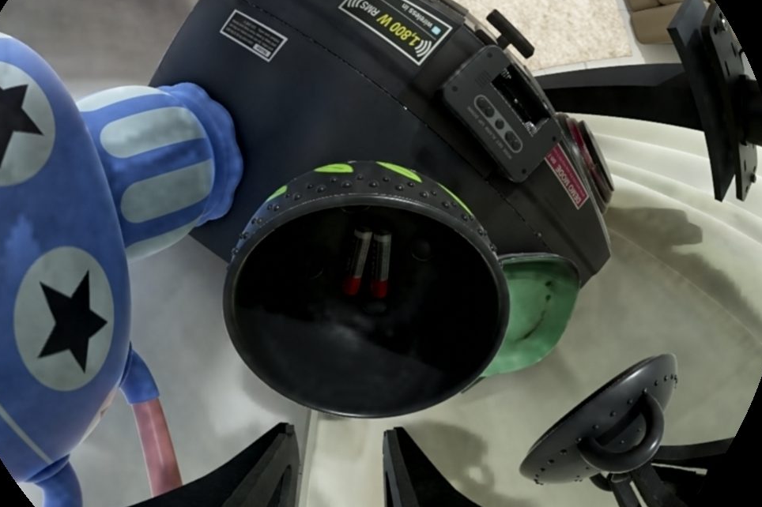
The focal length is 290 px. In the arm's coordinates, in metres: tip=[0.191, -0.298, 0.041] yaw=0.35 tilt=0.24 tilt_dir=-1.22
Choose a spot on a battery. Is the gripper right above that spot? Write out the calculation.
Battery: pixel (356, 273)
Where the gripper would land: (351, 263)
Gap right in the image ~ 0.002 m
Gap up in the image ~ -0.006 m
Image right, in the arm's axes = (cos(yaw), sin(yaw)) = (cos(0.35), sin(0.35)) = (0.939, 0.343)
Image up, in the arm's axes = (-sin(yaw), cos(yaw)) = (-0.343, 0.939)
Move = gap right * image right + gap up * image up = 0.002 * (0.939, 0.343) + (-0.006) * (-0.343, 0.939) = (0.004, -0.005) m
Target = tip + move = (0.191, -0.298) + (0.004, -0.005) = (0.195, -0.303) m
Distance to move = sqrt(0.004**2 + (-0.005)**2) = 0.006 m
Lined up (within 0.02 m)? 0.006 < 0.02, so yes
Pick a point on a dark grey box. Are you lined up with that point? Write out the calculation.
Dark grey box: pixel (484, 117)
Where the gripper would land: (351, 263)
Gap right in the image ~ 0.086 m
Gap up in the image ~ 0.089 m
Image right, in the arm's axes = (cos(yaw), sin(yaw)) = (cos(0.35), sin(0.35)) = (0.939, 0.343)
Image up, in the arm's axes = (-sin(yaw), cos(yaw)) = (-0.343, 0.939)
Move = gap right * image right + gap up * image up = 0.086 * (0.939, 0.343) + 0.089 * (-0.343, 0.939) = (0.050, 0.113) m
Target = tip + move = (0.191, -0.298) + (0.050, 0.113) = (0.241, -0.185) m
Distance to move = sqrt(0.050**2 + 0.113**2) = 0.124 m
Lined up (within 0.02 m)? 0.124 >= 0.02, so no
